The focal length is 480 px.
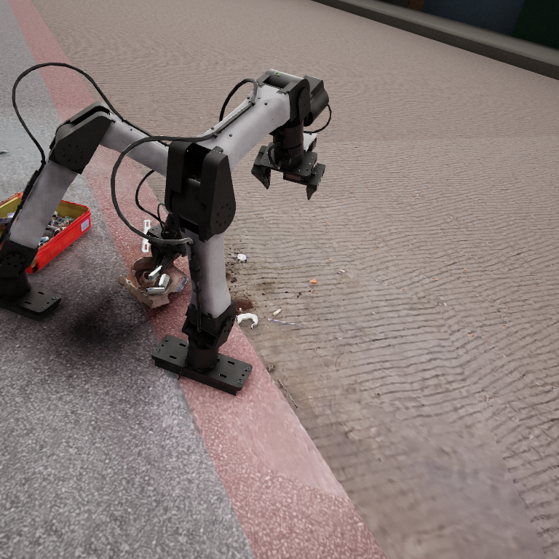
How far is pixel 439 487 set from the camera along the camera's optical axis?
109.6cm

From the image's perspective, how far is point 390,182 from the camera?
254.4 cm

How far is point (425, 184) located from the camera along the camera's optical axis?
259.8 cm

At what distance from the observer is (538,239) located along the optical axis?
7.341 feet

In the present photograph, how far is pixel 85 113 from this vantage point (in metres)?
0.917

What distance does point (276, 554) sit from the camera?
0.714 m

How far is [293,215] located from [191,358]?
118.9 centimetres

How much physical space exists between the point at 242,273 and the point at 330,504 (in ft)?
3.040

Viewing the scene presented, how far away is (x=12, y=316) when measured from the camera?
1036mm

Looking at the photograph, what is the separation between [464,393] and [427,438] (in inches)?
8.90

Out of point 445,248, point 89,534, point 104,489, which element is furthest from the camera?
point 445,248

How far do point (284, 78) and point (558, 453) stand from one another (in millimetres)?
1124

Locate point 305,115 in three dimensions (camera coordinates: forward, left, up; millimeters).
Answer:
(834, -45, 284)

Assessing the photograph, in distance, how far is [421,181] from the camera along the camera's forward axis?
2624 mm

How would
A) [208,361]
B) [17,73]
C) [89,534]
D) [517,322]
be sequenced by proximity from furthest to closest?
[17,73] > [517,322] > [208,361] > [89,534]

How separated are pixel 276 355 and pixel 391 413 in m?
0.340

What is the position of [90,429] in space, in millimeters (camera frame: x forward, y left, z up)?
(841, 329, -261)

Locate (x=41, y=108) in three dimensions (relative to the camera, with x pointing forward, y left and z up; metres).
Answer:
(2.111, 1.040, 0.750)

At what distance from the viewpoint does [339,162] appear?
2670mm

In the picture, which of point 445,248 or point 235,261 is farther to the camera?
point 445,248

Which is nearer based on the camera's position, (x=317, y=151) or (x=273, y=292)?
(x=273, y=292)

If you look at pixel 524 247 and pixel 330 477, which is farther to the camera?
pixel 524 247

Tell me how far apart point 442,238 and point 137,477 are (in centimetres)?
169.1
